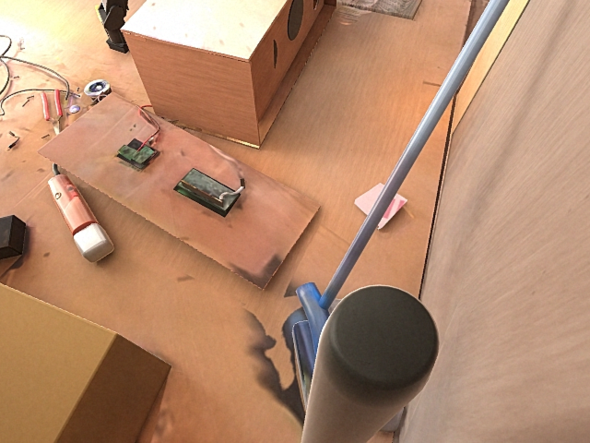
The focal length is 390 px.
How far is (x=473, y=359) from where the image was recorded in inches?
18.78

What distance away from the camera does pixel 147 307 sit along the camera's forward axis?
2.602ft

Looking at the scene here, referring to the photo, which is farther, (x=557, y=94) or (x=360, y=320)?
(x=557, y=94)

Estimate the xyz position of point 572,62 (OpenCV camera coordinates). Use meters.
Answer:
(0.317, -0.183, 0.469)

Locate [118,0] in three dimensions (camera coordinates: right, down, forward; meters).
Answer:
(-0.490, -0.612, 1.059)

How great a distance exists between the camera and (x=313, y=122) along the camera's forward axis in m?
1.049

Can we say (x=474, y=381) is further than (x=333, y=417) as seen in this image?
Yes

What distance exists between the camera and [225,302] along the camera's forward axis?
0.802 meters

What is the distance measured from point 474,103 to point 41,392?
0.952 m

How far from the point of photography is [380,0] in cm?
131.1

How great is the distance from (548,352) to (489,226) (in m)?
0.258

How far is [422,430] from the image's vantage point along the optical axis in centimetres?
56.9

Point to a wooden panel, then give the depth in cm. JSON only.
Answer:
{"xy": [226, 197], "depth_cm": 86.4}

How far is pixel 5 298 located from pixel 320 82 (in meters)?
0.919

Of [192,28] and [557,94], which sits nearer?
[557,94]

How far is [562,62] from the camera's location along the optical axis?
494 mm

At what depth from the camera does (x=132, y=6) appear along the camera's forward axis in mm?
1300

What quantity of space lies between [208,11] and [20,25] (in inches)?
33.17
